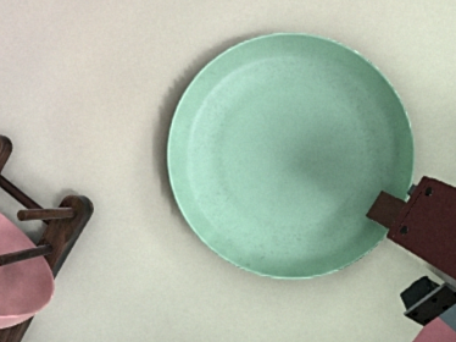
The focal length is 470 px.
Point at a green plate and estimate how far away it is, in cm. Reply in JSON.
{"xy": [243, 142], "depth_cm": 37.6}
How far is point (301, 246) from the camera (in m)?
0.380
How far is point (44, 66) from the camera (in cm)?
38.1
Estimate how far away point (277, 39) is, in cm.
34.8
